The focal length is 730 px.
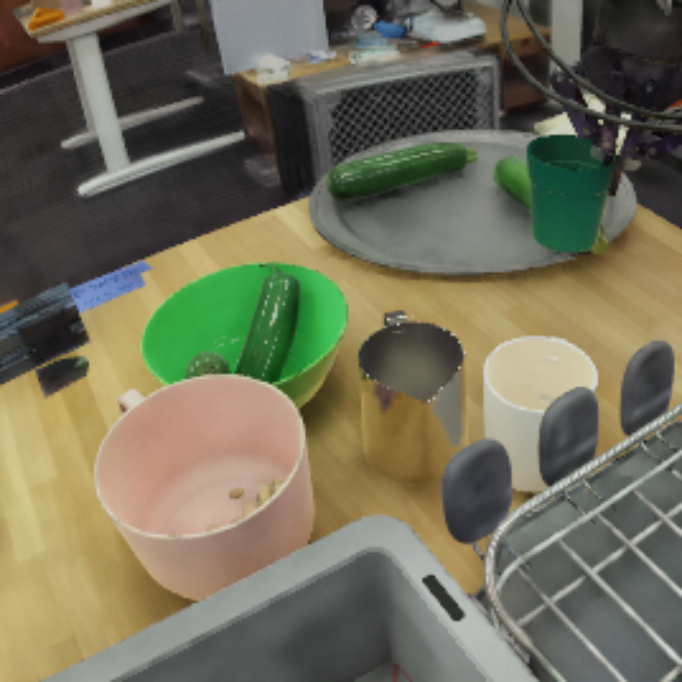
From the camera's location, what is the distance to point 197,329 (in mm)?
593

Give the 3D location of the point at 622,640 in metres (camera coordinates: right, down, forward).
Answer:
(0.152, 0.162, 0.356)

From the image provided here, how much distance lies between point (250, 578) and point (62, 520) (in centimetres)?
25.4

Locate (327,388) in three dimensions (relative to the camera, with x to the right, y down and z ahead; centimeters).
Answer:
(-1.1, 3.7, 57.2)

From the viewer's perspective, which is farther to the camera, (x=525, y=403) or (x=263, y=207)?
(x=263, y=207)

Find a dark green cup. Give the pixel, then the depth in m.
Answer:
(578,197), 0.555 m

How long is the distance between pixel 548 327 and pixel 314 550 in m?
0.360

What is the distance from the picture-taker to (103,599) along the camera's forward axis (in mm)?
441

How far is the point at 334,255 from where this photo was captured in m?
0.721

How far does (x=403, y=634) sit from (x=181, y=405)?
8.42 inches

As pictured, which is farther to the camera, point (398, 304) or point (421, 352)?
point (398, 304)

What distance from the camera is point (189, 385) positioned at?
46.3 centimetres

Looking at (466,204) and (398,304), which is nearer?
(398,304)

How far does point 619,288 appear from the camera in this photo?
0.636 meters

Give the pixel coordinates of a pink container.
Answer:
(156, 482)

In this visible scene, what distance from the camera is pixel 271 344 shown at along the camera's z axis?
0.546 meters

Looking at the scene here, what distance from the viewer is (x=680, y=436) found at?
1.534 ft

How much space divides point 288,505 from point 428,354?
16.2 centimetres

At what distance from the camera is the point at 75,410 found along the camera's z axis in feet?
1.927
